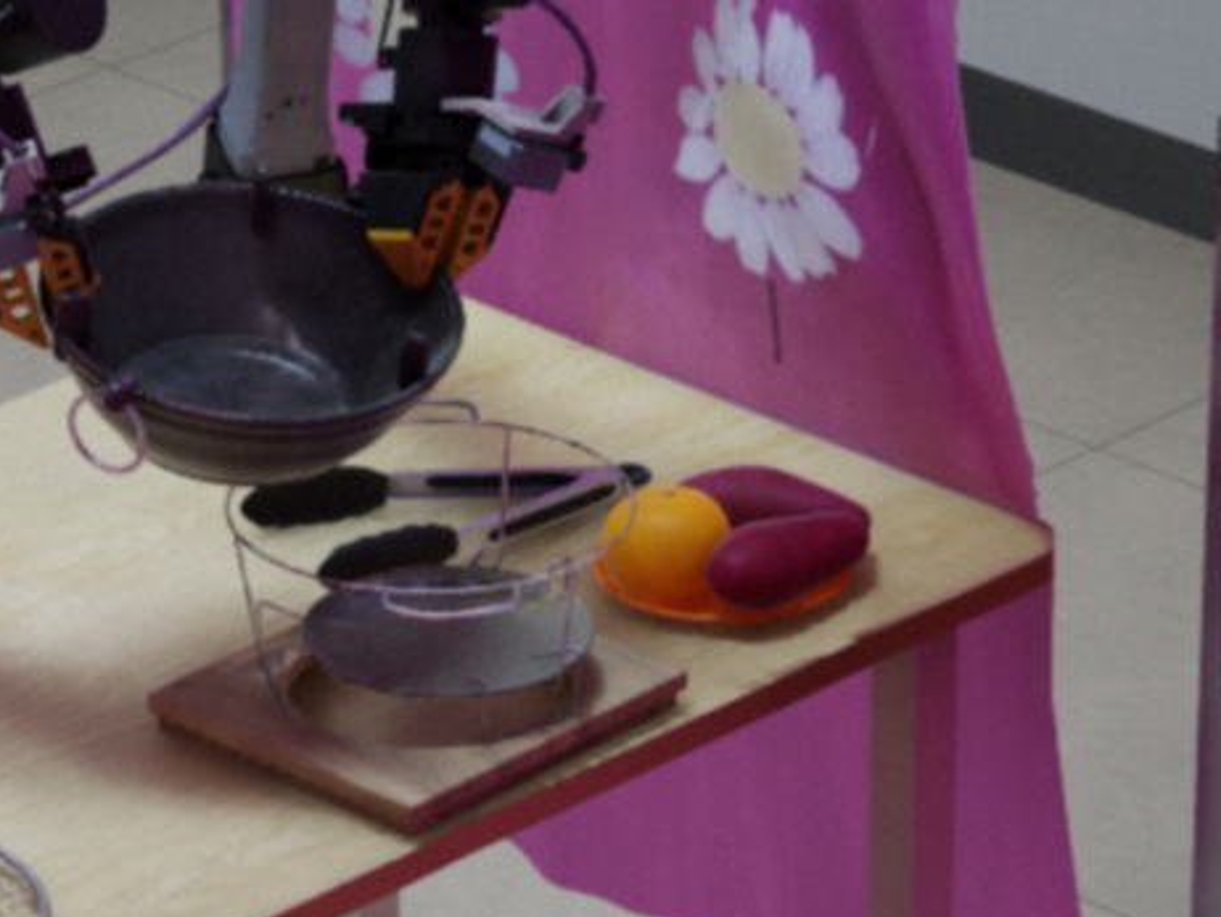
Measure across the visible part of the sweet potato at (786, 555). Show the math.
Actual size ≈ 5.0 cm
Edges: (781, 518), (793, 602)
Size in the image = √((793 - 781)² + (602 - 518)²) = 85 px
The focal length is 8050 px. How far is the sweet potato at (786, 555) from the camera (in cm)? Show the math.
Distance = focal length × actual size / size in the image = 8050 × 5.0 / 85 = 473.5 cm
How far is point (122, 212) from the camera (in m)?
4.523
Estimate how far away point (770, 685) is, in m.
4.598
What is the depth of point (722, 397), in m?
4.946
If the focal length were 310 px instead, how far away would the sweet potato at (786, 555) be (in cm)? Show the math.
Distance = focal length × actual size / size in the image = 310 × 5.0 / 85 = 18.2 cm
